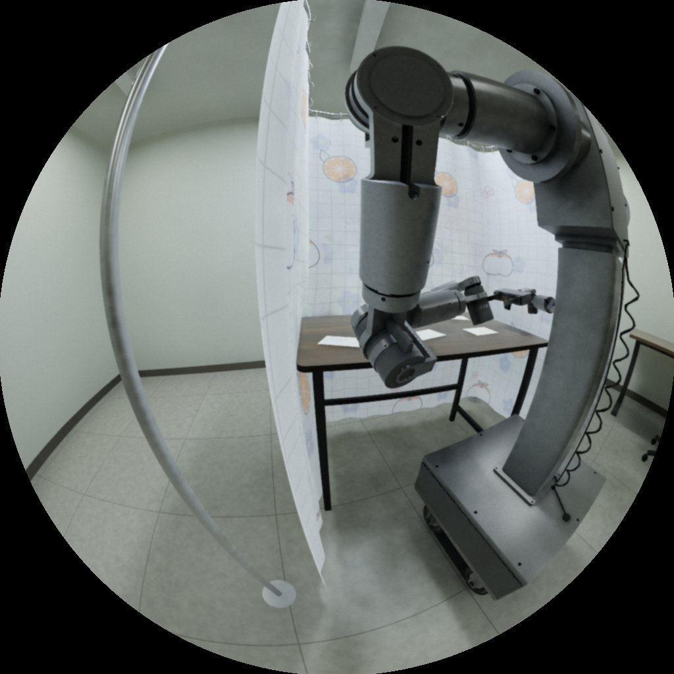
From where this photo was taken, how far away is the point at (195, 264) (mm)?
1892

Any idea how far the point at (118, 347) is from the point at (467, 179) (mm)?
1666

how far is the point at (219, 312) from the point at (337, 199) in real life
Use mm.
1631

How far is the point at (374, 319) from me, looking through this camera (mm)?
354

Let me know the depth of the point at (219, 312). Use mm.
2084

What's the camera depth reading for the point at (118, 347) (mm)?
156

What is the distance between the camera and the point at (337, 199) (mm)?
1013

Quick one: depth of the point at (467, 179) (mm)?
1047

